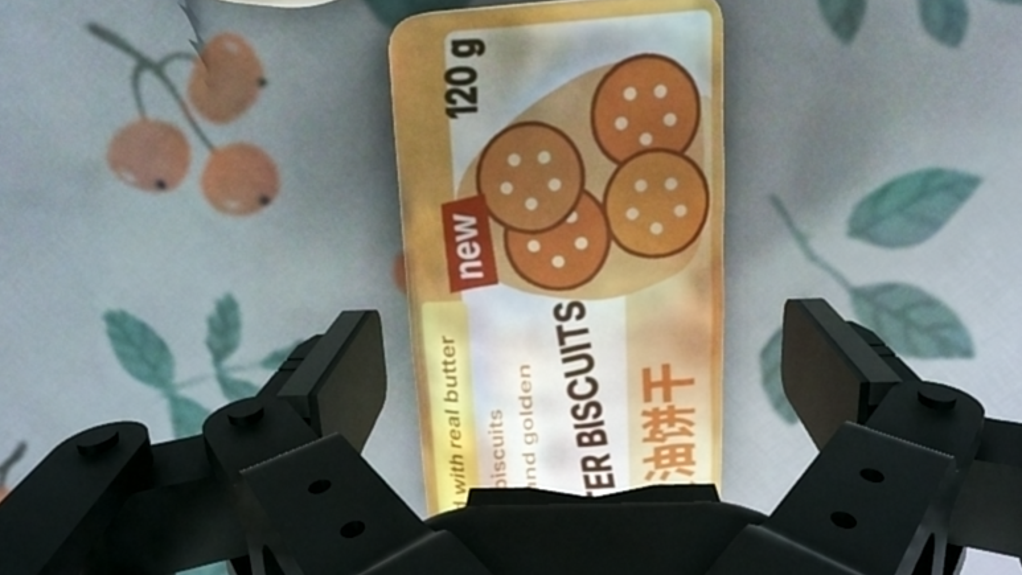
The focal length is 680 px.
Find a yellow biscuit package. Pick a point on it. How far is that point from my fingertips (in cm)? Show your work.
Where the fingertips would meet: at (581, 333), depth ≈ 15.1 cm
Yellow biscuit package: at (595, 311), depth ≈ 16.0 cm
Ahead = object depth - fingertip depth = 16.0 - 15.1 = 0.9 cm
Right of the fingertips ≈ 0.4 cm
Down from the fingertips ≈ -0.3 cm
Straight-line distance = √(ahead² + right² + down²) = √(0.9² + 0.4² + (-0.3)²) = 1.0 cm
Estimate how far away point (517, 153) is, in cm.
15.3
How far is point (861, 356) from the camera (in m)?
0.114
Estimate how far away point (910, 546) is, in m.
0.066
